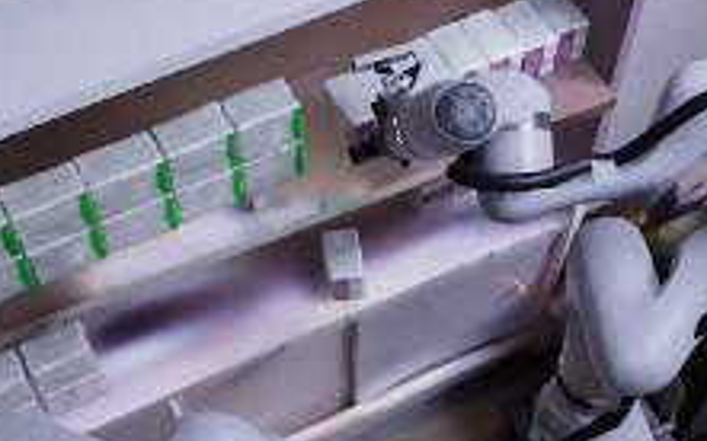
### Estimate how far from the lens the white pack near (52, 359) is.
About 1.63 m.

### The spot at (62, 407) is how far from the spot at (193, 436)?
About 0.84 m.

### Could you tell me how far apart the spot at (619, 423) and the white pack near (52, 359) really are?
About 0.84 m.

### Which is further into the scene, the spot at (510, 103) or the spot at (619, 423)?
The spot at (619, 423).

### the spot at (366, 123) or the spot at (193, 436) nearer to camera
The spot at (193, 436).

